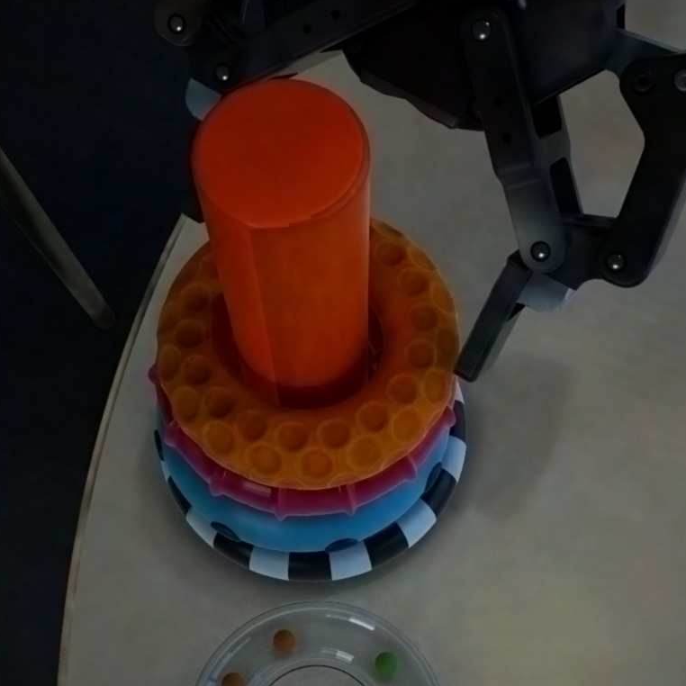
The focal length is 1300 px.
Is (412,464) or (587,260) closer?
(587,260)

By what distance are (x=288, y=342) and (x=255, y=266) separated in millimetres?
42

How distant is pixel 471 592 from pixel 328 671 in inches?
2.16

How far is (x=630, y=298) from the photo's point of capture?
48.9 centimetres

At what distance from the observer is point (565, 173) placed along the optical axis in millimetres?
350

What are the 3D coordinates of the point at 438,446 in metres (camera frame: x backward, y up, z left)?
(-0.418, -0.033, -0.031)

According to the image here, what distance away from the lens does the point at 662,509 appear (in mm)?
456

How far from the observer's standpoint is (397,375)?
0.366m

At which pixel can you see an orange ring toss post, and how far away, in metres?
[313, 218], 0.284 metres

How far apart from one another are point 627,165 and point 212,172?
0.876 feet

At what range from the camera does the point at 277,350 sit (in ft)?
1.135

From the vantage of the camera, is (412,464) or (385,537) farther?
(385,537)

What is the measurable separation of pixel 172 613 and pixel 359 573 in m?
0.066

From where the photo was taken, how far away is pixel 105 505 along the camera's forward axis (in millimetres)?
460

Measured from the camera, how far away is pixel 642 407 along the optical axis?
471 millimetres

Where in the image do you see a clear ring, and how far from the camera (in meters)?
(411, 677), 0.413 meters

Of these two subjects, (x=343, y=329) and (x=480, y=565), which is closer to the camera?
(x=343, y=329)

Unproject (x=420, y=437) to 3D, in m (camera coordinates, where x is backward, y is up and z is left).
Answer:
(-0.368, -0.027, -0.022)

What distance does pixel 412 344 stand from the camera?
37.0 cm
